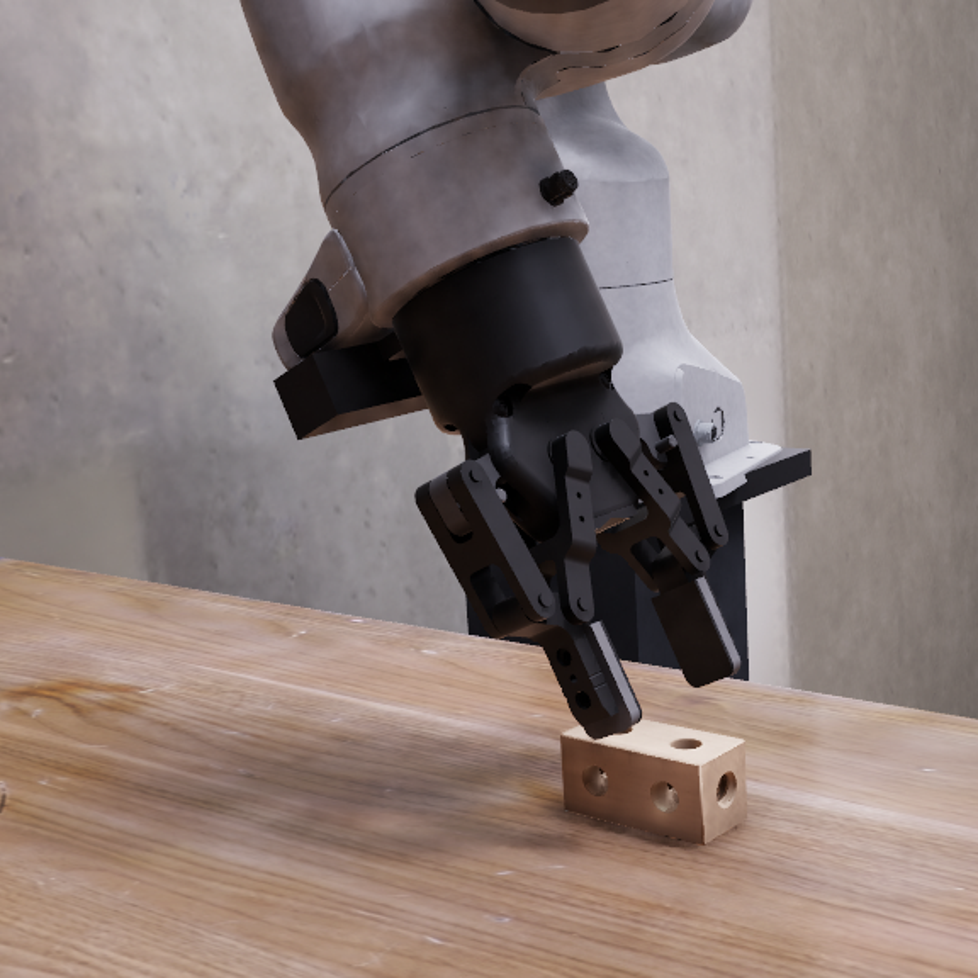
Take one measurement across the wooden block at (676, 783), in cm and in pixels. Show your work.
True span ≈ 6.8 cm
Edge pixels: (562, 760), (746, 797)
Span in pixels = √((746 - 562)² + (797 - 760)²) = 188 px
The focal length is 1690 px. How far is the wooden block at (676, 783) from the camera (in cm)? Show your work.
Depth = focal length · true span / span in pixels = 1690 · 6.8 / 188 = 61.1 cm
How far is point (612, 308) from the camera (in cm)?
108.9
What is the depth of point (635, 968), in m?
0.51
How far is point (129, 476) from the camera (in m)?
1.48
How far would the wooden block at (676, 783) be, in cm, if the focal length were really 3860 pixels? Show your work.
Depth = focal length · true span / span in pixels = 3860 · 6.8 / 188 = 139.6 cm
